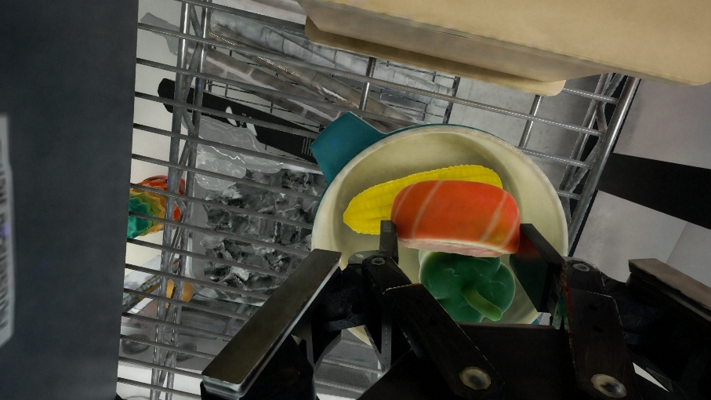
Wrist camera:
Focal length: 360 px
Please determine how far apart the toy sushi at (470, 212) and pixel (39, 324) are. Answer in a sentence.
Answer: Between the toy sushi at (470, 212) and pixel (39, 324), the distance is 19.1cm.
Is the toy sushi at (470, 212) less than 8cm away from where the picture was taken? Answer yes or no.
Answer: no
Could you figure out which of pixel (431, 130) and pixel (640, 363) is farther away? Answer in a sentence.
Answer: Comparing pixel (640, 363) and pixel (431, 130), the more distant object is pixel (431, 130).
